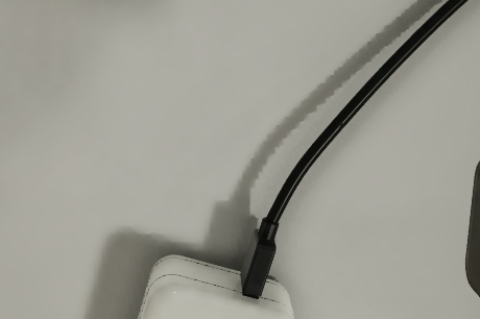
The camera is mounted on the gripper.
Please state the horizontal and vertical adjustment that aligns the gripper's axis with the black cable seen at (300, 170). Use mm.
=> The in-plane displacement from the gripper axis to the black cable seen at (300, 170) amounts to 29 mm to the right and 18 mm down.
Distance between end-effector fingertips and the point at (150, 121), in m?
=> The fingertips are 0.091 m from the point at (150, 121).
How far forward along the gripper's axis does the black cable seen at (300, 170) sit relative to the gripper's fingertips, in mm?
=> Estimated 74 mm.
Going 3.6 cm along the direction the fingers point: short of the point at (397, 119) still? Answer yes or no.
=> Yes.
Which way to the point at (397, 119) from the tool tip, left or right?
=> The point at (397, 119)? right.
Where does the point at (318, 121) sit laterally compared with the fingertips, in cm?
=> 3.7 cm to the right, roughly.
